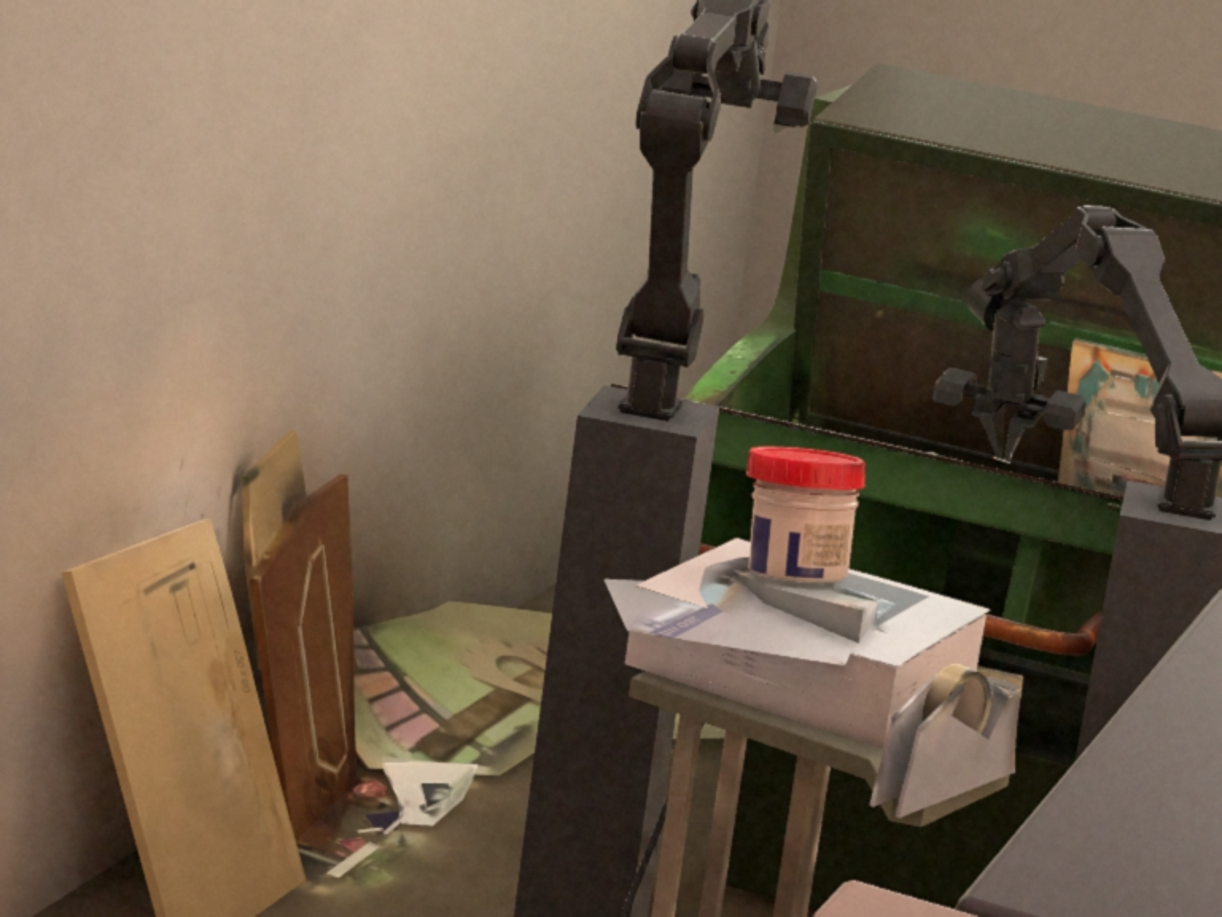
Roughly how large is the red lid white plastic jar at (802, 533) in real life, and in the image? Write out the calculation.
True size ≈ 10.6 cm
Edges: (751, 528), (850, 538)
Apparent size = √((850 − 751)² + (538 − 528)²) = 100 px
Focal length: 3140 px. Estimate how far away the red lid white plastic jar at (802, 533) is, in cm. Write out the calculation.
Depth = focal length × true size ÷ apparent size = 3140 × 10.6 ÷ 100 = 332.8 cm
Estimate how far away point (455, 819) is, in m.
4.691
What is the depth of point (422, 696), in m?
4.942
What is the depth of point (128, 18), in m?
3.924
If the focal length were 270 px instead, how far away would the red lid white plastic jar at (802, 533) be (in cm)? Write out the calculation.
Depth = focal length × true size ÷ apparent size = 270 × 10.6 ÷ 100 = 28.6 cm
